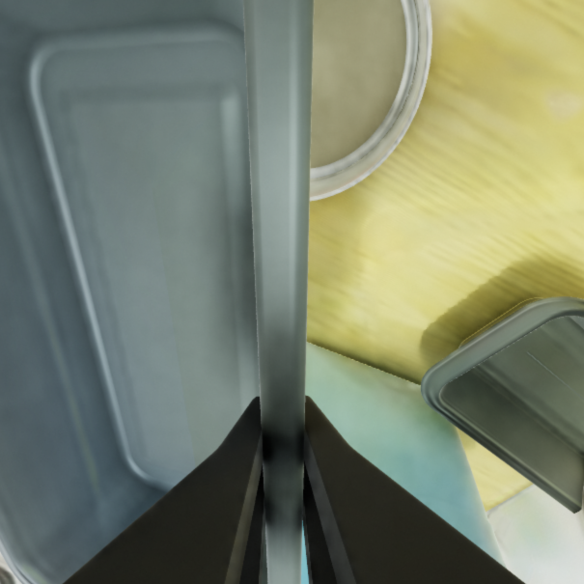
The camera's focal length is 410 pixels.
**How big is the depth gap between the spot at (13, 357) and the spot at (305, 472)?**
0.05 m.

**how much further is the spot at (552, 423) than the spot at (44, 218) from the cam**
Something like 0.24 m.

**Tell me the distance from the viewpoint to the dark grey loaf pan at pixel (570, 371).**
Estimated at 0.35 m.

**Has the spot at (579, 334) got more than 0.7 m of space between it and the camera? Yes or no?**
no

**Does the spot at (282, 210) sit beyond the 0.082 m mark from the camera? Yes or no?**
no

